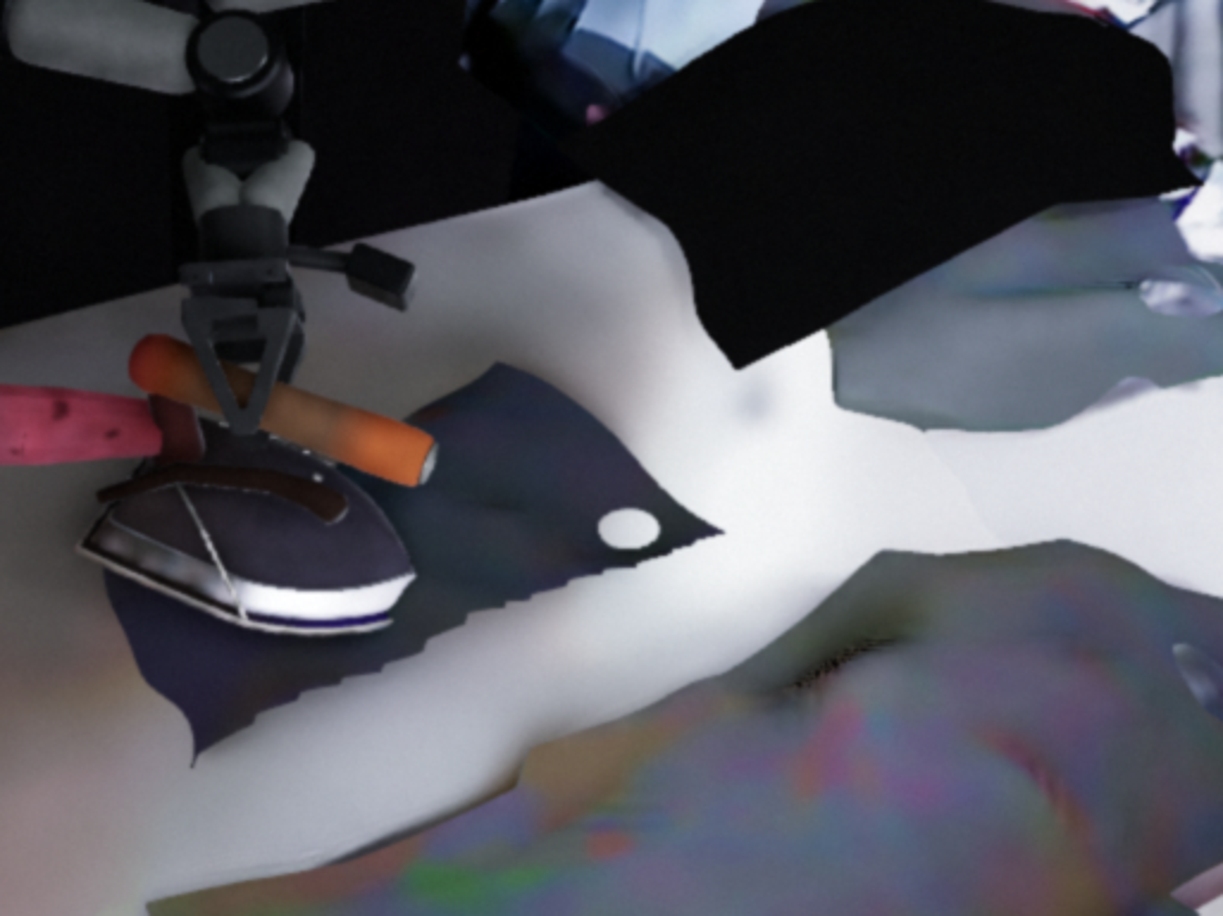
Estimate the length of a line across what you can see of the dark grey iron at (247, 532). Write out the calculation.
True size ≈ 15.8 cm
Opposite edges: (217, 616), (301, 389)
Size in the image = √((301 − 217)² + (616 − 389)²) = 242 px
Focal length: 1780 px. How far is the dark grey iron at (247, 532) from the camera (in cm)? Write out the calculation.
Depth = focal length × true size ÷ size in the image = 1780 × 15.8 ÷ 242 = 116.2 cm
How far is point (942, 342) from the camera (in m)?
1.366
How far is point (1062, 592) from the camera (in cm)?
121.6
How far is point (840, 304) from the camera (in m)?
1.393
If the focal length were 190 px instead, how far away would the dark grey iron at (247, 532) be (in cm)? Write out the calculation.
Depth = focal length × true size ÷ size in the image = 190 × 15.8 ÷ 242 = 12.4 cm
